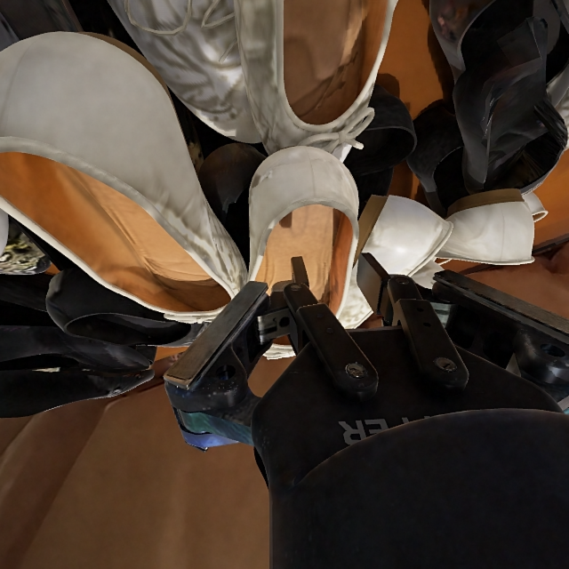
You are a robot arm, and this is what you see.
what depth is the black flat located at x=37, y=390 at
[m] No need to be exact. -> 0.28 metres from the camera.
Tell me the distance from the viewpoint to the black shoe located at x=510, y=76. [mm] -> The black shoe located at x=510, y=76 sits about 165 millimetres away.
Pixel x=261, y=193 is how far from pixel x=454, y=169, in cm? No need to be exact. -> That's roughly 32 centimetres.
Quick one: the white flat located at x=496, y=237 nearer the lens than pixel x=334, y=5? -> No.
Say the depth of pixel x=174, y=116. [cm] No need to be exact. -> Around 11 centimetres.
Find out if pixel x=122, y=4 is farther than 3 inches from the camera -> Yes.
